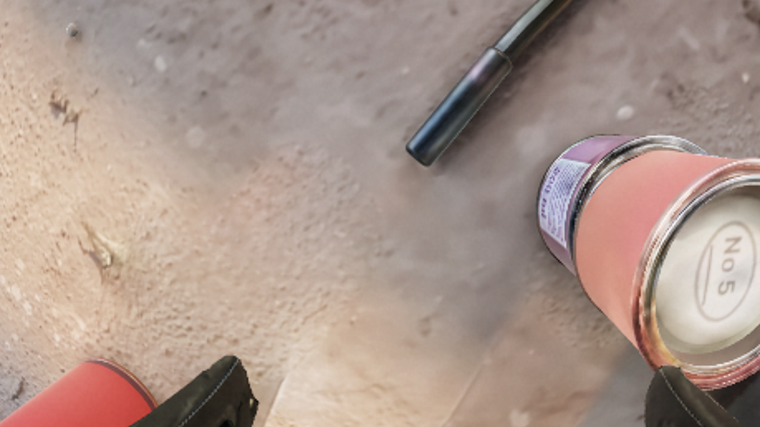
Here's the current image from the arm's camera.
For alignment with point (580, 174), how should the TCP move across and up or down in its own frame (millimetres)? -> Right: 55 millimetres, then down: 11 millimetres
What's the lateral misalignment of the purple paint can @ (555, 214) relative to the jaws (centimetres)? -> Right: 4.7 centimetres
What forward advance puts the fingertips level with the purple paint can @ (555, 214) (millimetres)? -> 125 millimetres
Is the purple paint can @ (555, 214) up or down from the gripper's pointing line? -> Down
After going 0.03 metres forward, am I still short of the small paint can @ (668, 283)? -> Yes
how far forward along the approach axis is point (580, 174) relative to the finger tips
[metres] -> 0.121 metres
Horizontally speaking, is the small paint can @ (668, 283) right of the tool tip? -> Yes
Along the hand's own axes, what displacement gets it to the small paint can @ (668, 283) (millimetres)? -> Right: 69 millimetres, then down: 11 millimetres, then forward: 46 millimetres
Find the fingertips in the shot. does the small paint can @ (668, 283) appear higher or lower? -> Higher
